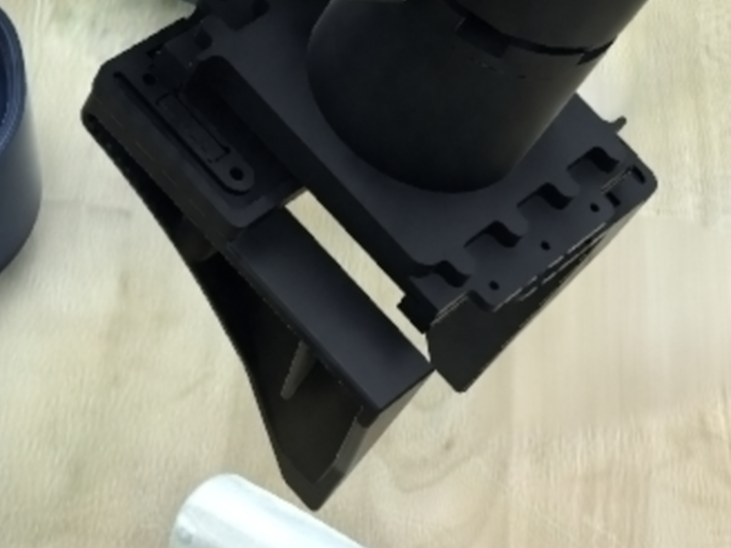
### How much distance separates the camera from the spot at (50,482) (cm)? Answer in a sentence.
That's 74 centimeters.

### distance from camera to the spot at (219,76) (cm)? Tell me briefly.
Looks like 56 centimeters.

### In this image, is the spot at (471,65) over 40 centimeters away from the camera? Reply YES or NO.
YES

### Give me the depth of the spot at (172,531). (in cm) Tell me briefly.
About 69 centimeters.

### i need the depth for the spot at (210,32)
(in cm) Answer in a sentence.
It's roughly 56 centimeters from the lens.

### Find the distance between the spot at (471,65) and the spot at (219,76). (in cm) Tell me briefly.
Best guess: 7 centimeters.

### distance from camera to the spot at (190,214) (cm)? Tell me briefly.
Roughly 57 centimeters.

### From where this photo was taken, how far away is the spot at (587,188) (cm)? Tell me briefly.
Estimated at 59 centimeters.

